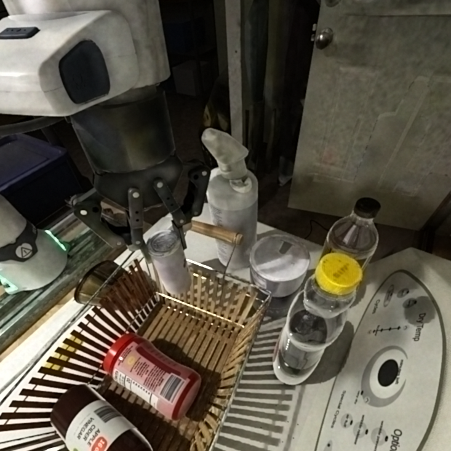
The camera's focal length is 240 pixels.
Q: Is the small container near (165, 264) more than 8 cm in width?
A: Nope.
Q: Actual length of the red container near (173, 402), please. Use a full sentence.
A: Judging from the image, the red container near (173, 402) is about 12.9 cm long.
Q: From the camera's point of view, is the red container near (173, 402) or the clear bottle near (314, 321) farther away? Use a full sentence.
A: Out of the clear bottle near (314, 321) and the red container near (173, 402), the one further from the camera is the red container.
